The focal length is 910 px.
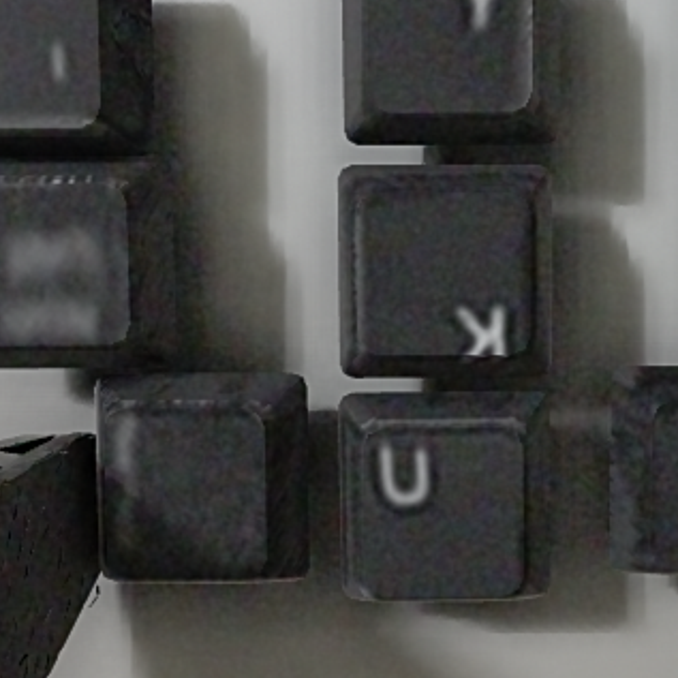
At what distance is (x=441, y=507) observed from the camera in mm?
74

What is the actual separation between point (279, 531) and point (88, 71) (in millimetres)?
39

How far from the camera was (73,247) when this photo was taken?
0.075 m

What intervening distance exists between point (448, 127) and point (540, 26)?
1.1 cm

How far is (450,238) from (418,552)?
25 millimetres

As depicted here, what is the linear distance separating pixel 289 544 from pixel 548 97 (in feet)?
0.139

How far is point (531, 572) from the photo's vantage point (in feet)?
0.243

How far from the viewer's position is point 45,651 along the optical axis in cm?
7.6

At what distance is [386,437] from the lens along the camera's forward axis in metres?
0.074

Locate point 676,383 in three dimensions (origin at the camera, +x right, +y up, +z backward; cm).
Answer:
(2.7, -0.4, -7.2)

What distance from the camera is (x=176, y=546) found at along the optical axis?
0.077 m

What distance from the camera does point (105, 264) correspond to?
7.5 centimetres

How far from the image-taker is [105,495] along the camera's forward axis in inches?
3.05

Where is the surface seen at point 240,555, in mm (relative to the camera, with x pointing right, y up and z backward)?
(-8, -17, -76)

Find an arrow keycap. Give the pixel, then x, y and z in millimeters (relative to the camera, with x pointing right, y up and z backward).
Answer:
(484,56), at (11, 22, -69)
